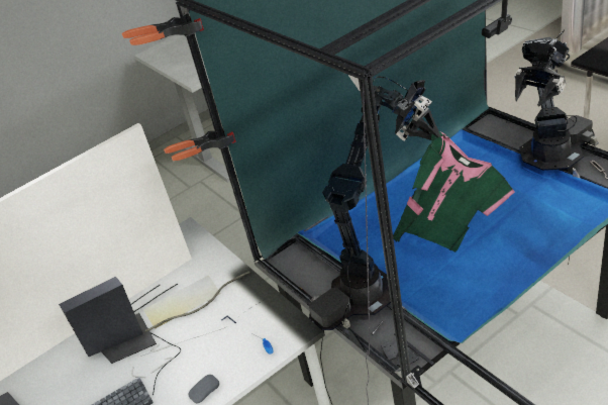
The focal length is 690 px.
camera-to-short-sleeved garment distance: 208 cm.
the black computer equipment at column 106, row 312 physical width: 21 cm.
